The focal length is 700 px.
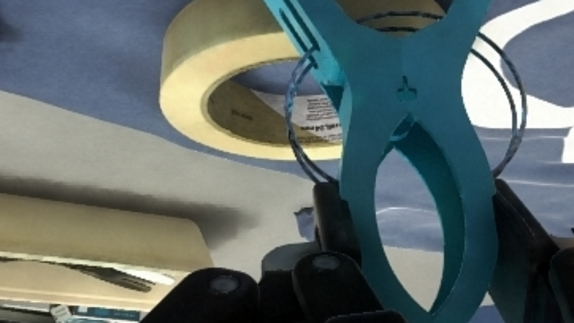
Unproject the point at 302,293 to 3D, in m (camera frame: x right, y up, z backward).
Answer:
(0.002, -0.022, -0.118)

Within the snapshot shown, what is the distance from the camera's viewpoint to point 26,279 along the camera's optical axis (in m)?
0.545

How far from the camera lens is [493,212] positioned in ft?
0.508

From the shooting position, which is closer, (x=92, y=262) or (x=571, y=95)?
(x=571, y=95)

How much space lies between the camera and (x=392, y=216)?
0.481 metres

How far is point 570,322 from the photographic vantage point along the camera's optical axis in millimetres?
112

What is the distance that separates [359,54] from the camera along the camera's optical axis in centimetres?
16.9

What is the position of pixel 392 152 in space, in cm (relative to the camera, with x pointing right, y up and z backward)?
(5.6, 0.5, -37.8)

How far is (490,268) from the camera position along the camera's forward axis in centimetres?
15.0

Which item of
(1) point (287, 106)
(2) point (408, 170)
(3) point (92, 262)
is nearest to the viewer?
(1) point (287, 106)

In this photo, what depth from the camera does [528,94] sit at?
313 millimetres

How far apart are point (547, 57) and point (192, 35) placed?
145mm

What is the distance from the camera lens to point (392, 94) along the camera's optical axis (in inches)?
6.50

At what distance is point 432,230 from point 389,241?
3.3cm

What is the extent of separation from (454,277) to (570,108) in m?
0.188

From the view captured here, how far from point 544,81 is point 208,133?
0.144m
